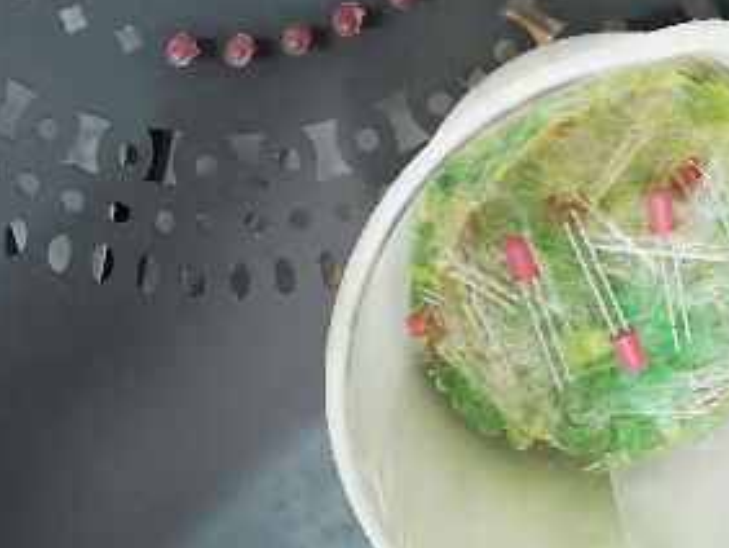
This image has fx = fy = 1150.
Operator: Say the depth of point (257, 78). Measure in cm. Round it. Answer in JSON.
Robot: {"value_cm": 25}
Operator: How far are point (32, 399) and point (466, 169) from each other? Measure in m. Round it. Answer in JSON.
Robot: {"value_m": 0.12}
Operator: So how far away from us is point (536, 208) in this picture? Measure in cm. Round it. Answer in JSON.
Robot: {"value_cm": 23}
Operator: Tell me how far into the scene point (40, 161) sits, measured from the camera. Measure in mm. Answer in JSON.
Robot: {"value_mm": 262}
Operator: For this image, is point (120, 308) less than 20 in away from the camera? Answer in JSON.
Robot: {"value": true}
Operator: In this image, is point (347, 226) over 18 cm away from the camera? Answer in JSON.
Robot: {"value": true}
